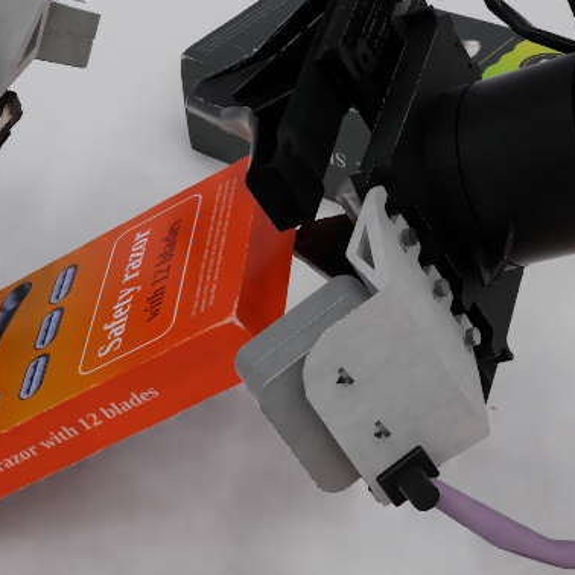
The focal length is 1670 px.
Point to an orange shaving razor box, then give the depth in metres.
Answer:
[105, 320], 0.578 metres

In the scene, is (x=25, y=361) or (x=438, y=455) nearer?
(x=438, y=455)

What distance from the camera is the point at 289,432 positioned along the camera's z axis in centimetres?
43.3

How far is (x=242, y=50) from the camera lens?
775 millimetres

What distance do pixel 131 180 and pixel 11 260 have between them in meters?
0.079

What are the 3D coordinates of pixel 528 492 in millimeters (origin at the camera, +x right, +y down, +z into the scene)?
(87, 74, 608)

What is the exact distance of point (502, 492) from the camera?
609 millimetres

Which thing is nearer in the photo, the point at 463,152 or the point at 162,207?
the point at 463,152

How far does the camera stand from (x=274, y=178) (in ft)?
1.498

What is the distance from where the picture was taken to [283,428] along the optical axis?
1.417 ft

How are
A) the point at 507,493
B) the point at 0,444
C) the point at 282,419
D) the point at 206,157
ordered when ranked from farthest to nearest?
the point at 206,157
the point at 507,493
the point at 0,444
the point at 282,419

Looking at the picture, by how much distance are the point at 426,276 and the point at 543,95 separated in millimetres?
60

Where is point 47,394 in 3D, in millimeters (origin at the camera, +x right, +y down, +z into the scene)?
(-81, 36, 563)

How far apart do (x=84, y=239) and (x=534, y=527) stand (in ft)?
0.871

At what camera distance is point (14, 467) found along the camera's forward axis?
57.4cm

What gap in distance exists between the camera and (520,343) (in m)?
0.676

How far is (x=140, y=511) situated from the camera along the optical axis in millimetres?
615

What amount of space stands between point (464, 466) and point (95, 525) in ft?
0.452
